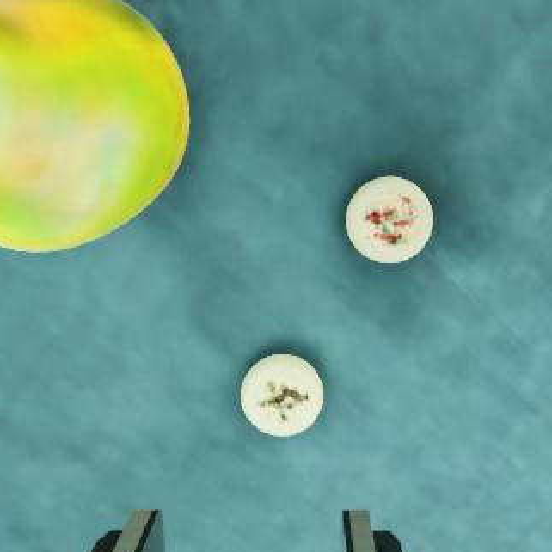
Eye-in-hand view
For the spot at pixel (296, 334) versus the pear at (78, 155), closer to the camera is the pear at (78, 155).
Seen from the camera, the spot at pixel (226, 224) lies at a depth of 231 millimetres.
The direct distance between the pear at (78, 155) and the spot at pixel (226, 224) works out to 67 millimetres.
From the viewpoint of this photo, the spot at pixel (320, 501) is 250 millimetres away.
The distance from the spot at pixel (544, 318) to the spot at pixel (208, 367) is 110 millimetres.
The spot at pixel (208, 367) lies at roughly 242 millimetres from the camera.
